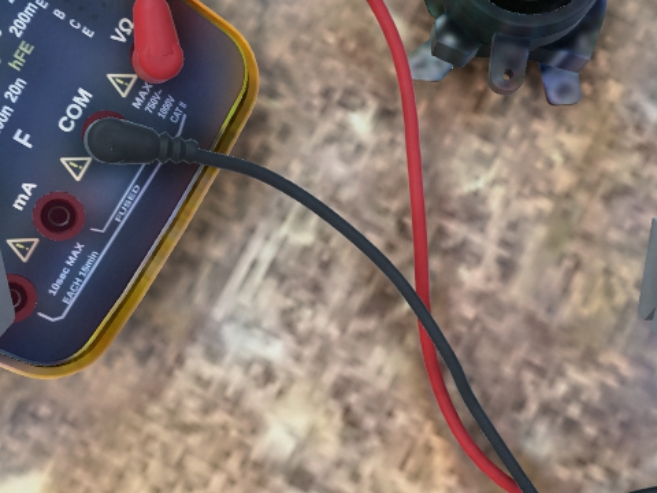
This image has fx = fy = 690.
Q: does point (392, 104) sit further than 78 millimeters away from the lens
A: Yes.
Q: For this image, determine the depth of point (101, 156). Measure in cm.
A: 12.3 centimeters.
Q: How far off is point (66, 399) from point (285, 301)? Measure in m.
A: 0.057 meters.
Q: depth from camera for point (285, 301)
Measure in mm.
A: 167 millimeters.
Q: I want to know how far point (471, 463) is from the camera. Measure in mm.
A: 163 millimeters.
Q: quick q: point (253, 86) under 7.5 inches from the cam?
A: Yes.
